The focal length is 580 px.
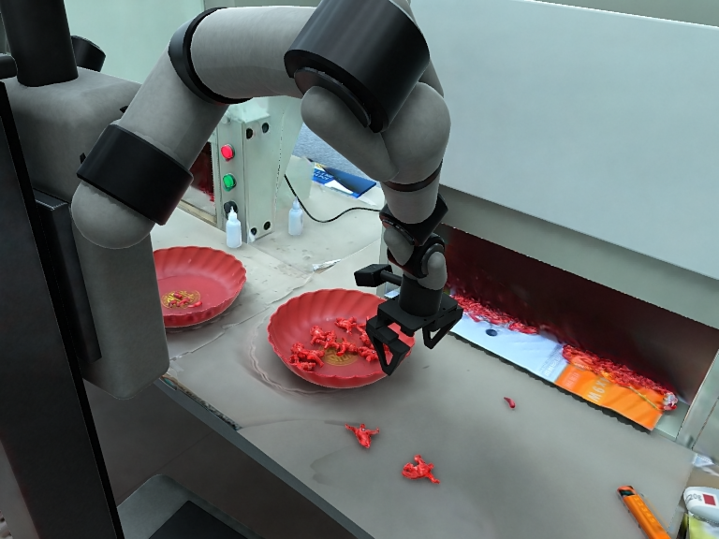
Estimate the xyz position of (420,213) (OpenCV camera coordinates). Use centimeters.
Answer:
(6.4, -5.8, 60.4)

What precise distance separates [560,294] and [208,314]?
619 mm

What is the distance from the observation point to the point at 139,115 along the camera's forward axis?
22.08 inches

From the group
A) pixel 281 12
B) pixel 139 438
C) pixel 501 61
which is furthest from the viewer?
pixel 139 438

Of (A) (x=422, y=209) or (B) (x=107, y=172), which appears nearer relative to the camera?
(B) (x=107, y=172)

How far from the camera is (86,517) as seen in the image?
826mm

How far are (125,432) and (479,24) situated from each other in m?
1.511

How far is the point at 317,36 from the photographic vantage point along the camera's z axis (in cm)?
37.8

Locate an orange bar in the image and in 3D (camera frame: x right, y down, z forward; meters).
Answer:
(636,503), at (0.367, 0.311, 0.768)

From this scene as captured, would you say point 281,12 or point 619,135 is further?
point 619,135

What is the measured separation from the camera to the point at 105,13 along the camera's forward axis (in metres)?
1.303

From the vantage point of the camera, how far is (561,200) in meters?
0.834

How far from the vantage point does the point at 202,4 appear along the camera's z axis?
1102mm

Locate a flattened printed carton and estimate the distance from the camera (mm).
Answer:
(552,362), 1004 mm

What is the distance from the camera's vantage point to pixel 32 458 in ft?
2.331

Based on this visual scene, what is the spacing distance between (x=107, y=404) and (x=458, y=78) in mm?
1517

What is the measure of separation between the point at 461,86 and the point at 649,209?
1.040 feet

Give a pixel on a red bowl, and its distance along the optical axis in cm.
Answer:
(208, 273), 118.8 cm

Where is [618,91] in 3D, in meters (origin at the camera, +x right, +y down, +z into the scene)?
(0.326, -0.225, 0.730)

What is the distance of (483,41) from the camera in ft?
2.675
